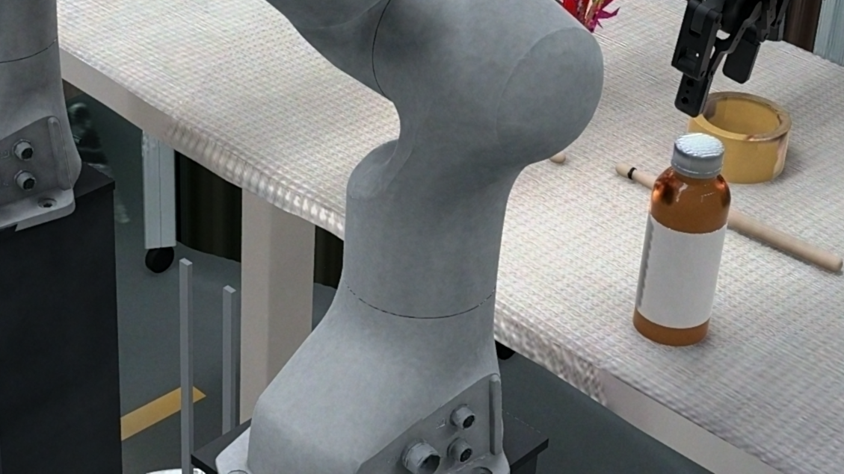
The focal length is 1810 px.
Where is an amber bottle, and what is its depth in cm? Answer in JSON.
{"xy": [700, 228], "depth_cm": 142.2}
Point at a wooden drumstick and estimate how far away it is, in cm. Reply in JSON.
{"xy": [766, 232], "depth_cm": 162.2}
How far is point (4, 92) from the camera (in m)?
1.527
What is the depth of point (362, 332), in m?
1.264
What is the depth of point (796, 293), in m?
1.559
